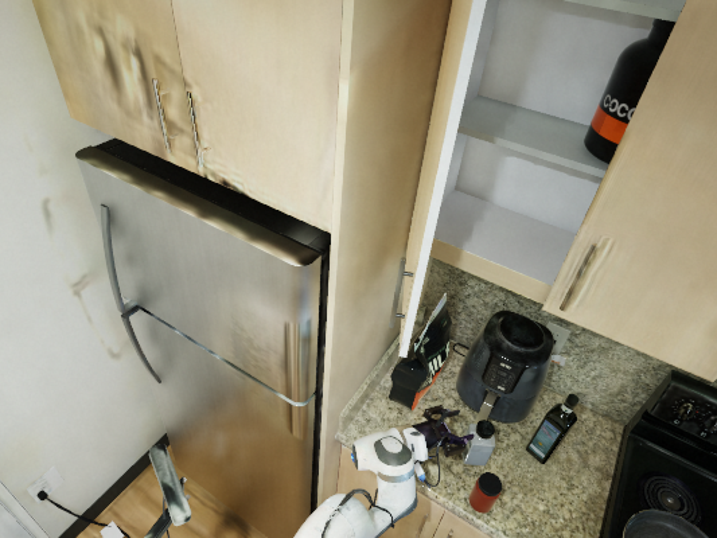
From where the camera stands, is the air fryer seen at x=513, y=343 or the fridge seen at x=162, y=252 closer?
fridge

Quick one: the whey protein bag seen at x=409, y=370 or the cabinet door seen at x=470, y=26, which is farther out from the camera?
whey protein bag

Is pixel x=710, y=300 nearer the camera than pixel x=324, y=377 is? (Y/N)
Y.

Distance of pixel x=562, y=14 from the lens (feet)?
3.8

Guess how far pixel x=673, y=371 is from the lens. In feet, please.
4.9

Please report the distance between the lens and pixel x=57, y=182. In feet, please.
4.6

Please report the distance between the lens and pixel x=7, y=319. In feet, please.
4.8

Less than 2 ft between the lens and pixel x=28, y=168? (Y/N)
N.

